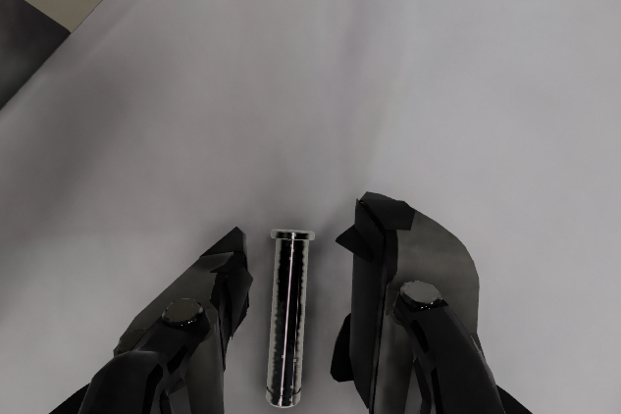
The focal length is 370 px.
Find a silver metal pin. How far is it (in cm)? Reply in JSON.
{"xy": [290, 263], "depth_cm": 12.7}
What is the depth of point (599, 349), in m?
0.144
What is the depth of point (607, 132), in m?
0.157
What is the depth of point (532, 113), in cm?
15.6
